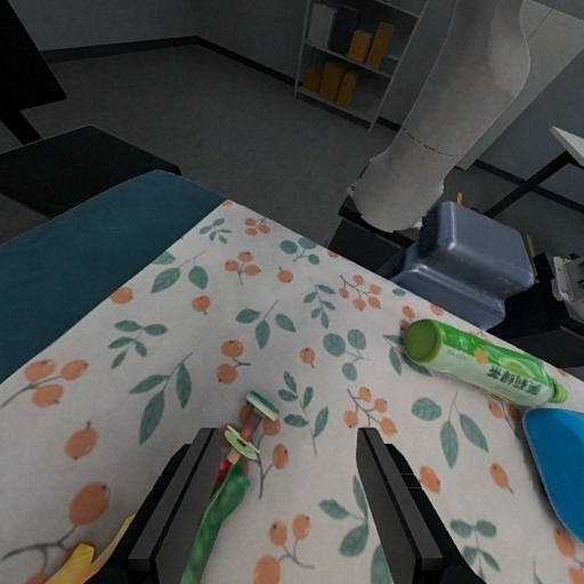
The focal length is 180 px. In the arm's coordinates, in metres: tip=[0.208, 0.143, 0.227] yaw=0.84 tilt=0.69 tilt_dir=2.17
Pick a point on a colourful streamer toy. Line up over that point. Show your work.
Colourful streamer toy: pixel (233, 491)
Where the gripper would land: (266, 414)
Offset right in the image ~ -0.027 m
Offset up in the image ~ -0.063 m
Image right, in the arm's axes = (cos(yaw), sin(yaw)) = (cos(0.84), sin(0.84)) = (0.667, 0.745)
Image up, in the arm's axes = (-sin(yaw), cos(yaw)) = (-0.745, 0.667)
Move = offset right * image right + offset up * image up = -0.027 * (0.667, 0.745) + (-0.063) * (-0.745, 0.667) = (0.029, -0.062) m
Goal = tip + move = (0.208, 0.143) + (0.029, -0.062) = (0.237, 0.081) m
Distance to move = sqrt(0.029**2 + (-0.062)**2) = 0.068 m
Already lined up (within 0.02 m)? 0.068 >= 0.02, so no
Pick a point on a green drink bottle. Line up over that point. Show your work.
Green drink bottle: pixel (518, 387)
Where the gripper would land: (266, 414)
Offset right in the image ~ 0.312 m
Offset up in the image ~ 0.025 m
Image right, in the arm's axes = (cos(yaw), sin(yaw)) = (cos(0.84), sin(0.84)) = (0.667, 0.745)
Image up, in the arm's axes = (-sin(yaw), cos(yaw)) = (-0.745, 0.667)
Move = offset right * image right + offset up * image up = 0.312 * (0.667, 0.745) + 0.025 * (-0.745, 0.667) = (0.189, 0.249) m
Goal = tip + move = (0.208, 0.143) + (0.189, 0.249) = (0.397, 0.392) m
Distance to move = sqrt(0.189**2 + 0.249**2) = 0.313 m
Already lined up (within 0.02 m)? 0.313 >= 0.02, so no
